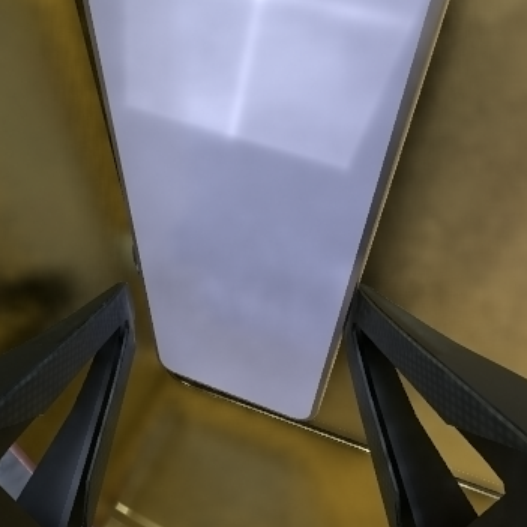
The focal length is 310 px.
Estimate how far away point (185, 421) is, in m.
0.16
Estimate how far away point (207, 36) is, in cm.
6.7
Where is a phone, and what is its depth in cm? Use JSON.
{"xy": [338, 41], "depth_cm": 5.9}
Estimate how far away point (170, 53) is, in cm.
7.2
